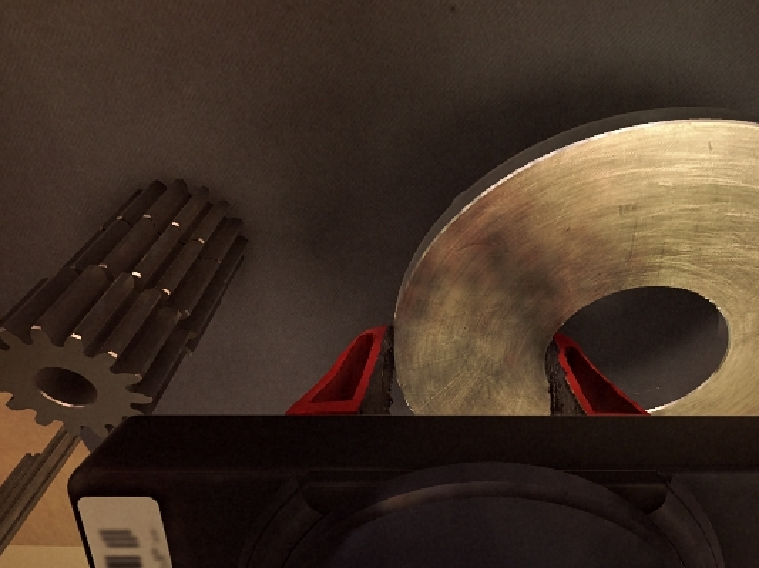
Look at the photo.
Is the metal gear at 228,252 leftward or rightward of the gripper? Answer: Left, I think.
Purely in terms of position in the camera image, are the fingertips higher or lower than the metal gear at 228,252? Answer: The fingertips are lower in the camera image.
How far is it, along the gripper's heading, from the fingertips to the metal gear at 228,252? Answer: 35 millimetres.
